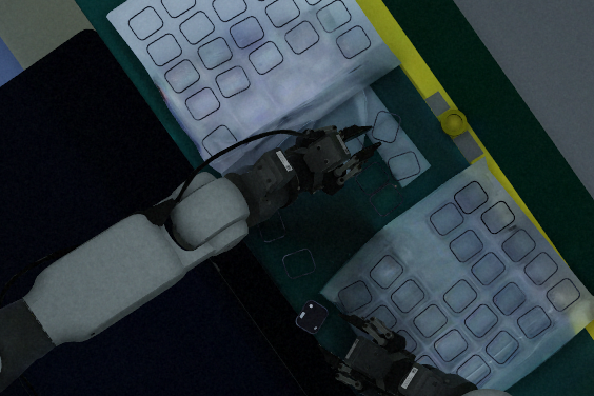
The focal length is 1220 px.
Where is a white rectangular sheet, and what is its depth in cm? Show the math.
Position in the image: (414, 238)
Endpoints: (396, 217), (526, 375)
Size in the image = √((526 - 396)² + (375 - 217)²) = 205 px
Physical size ≈ 29.3 cm
Distance from the camera = focal length · physical size / size in the image = 1220 · 29.3 / 205 = 174.4 cm
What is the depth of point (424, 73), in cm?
177.9
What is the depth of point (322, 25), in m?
1.720
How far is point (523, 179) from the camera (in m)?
1.783
